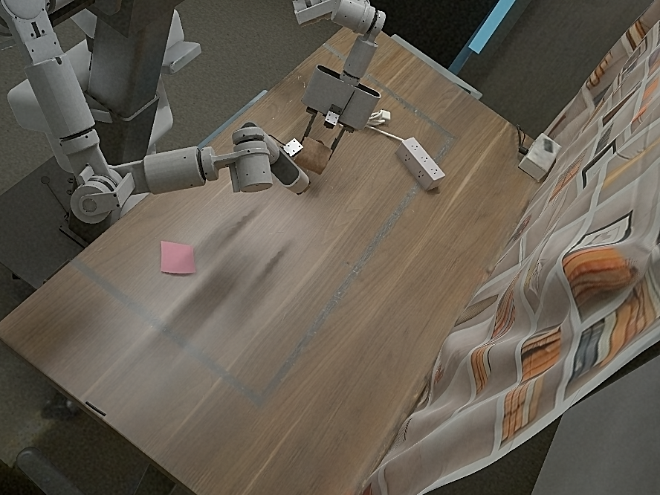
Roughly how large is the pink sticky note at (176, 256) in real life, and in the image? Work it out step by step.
True size: about 7.0 cm
Opposite edges: (161, 256), (193, 257)
Size in pixels = sqrt((193 - 161)^2 + (257 - 256)^2) = 32 px
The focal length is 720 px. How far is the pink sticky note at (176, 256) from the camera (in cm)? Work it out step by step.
Depth = focal length * true size / size in pixels = 720 * 7.0 / 32 = 157.5 cm
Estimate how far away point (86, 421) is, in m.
2.208
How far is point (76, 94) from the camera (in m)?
1.182
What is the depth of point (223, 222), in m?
1.654
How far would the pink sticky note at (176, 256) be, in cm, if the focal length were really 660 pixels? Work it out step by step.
Depth = focal length * true size / size in pixels = 660 * 7.0 / 32 = 144.4 cm
